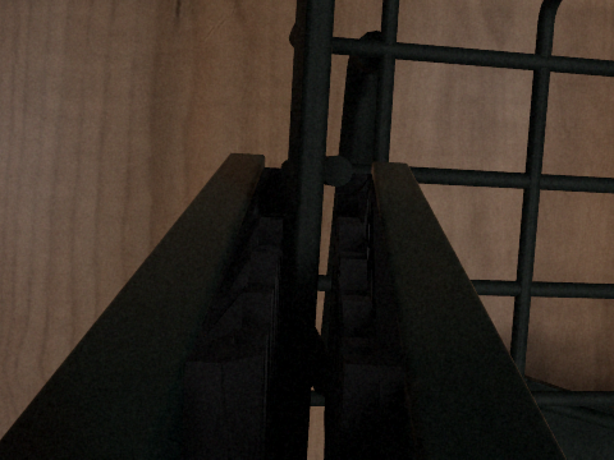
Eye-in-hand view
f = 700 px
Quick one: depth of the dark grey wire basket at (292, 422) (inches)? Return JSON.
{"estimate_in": 2.4}
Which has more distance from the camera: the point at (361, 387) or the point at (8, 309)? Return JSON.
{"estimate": "point at (8, 309)"}
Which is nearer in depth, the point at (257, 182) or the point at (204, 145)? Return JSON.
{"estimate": "point at (257, 182)"}
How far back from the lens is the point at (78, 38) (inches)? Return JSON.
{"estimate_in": 9.4}
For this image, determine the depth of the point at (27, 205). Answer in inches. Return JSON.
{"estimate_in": 9.5}
